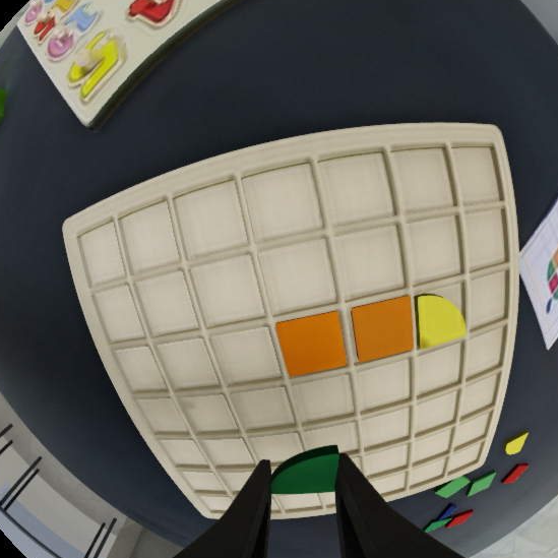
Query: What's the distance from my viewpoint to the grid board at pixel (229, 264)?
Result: Roughly 0.103m
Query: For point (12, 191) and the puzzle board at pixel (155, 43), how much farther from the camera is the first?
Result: Roughly 0.028m
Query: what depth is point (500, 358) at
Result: Roughly 0.103m
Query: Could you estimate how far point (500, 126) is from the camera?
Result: Roughly 0.086m
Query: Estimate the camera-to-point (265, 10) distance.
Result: Roughly 0.083m
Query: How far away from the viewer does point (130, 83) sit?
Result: Roughly 0.091m
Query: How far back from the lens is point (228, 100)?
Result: Roughly 0.095m
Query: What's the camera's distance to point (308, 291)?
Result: Roughly 0.103m
